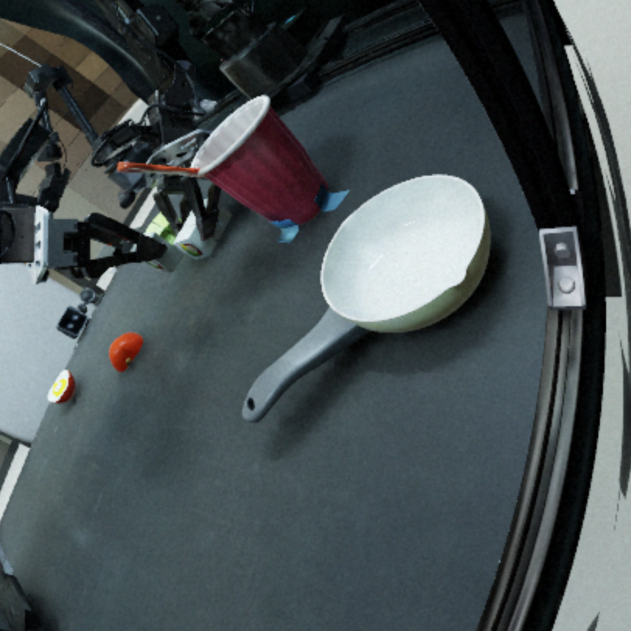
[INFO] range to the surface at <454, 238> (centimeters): 29.6
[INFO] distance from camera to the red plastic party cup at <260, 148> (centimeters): 35.9
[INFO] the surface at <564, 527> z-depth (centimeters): 16.2
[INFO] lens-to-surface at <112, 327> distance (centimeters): 62.4
